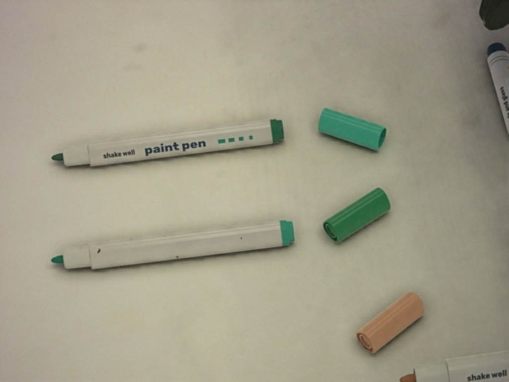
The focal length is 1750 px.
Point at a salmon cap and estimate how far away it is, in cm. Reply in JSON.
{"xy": [412, 311], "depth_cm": 76.7}
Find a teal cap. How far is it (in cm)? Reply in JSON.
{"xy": [352, 127], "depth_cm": 83.0}
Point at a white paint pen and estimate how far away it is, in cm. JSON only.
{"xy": [285, 231], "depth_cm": 79.7}
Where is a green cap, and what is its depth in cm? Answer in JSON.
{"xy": [355, 221], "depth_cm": 79.9}
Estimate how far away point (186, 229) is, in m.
0.813
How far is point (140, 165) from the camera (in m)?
0.837
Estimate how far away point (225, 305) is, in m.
0.786
